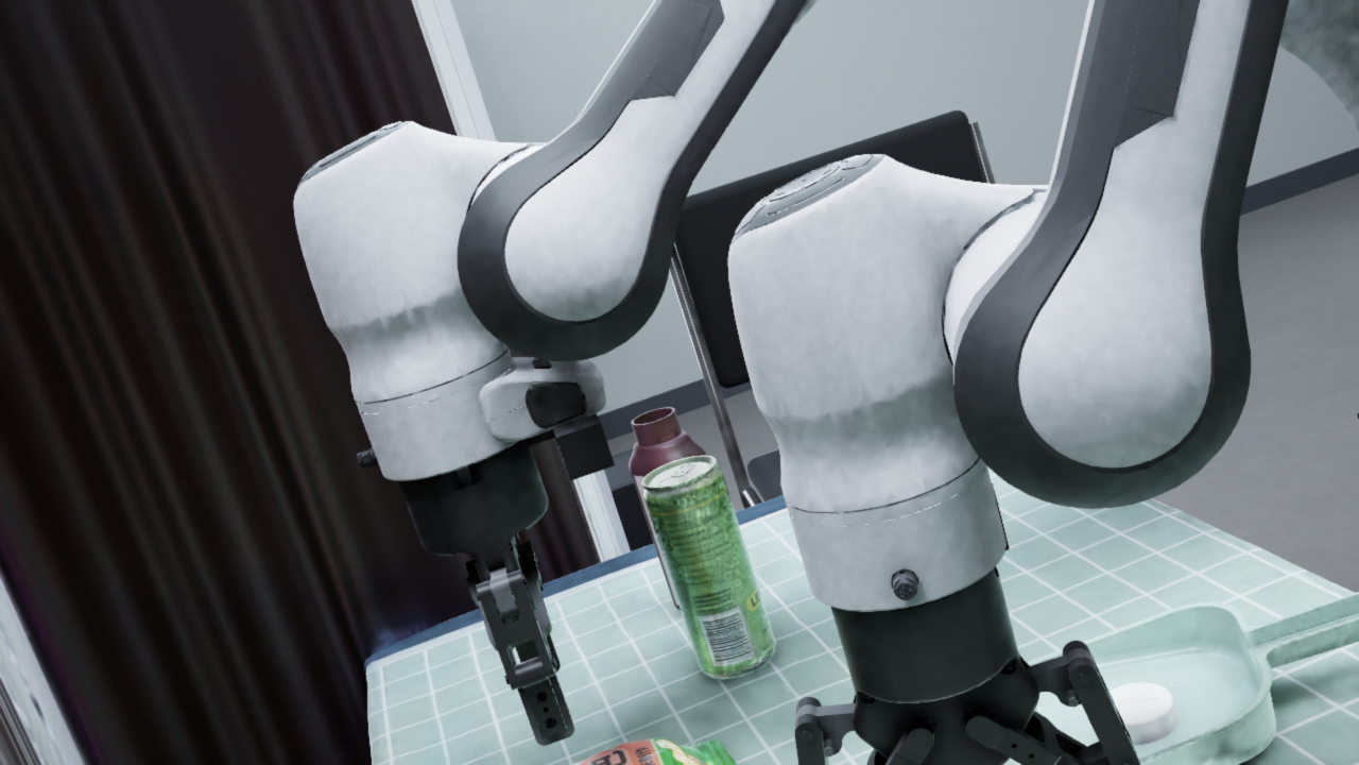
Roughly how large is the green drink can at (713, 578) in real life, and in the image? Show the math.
Actual span ≈ 15.5 cm
Edges: (675, 460), (745, 674)
Apparent span = √((745 - 675)² + (674 - 460)²) = 225 px
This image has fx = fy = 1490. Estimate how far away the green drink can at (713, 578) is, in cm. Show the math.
Depth = focal length · actual span / apparent span = 1490 · 15.5 / 225 = 102.6 cm
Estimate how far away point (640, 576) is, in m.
1.258
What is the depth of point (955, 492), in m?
0.609
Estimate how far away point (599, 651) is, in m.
1.140
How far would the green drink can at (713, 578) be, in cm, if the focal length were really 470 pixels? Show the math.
Depth = focal length · actual span / apparent span = 470 · 15.5 / 225 = 32.4 cm
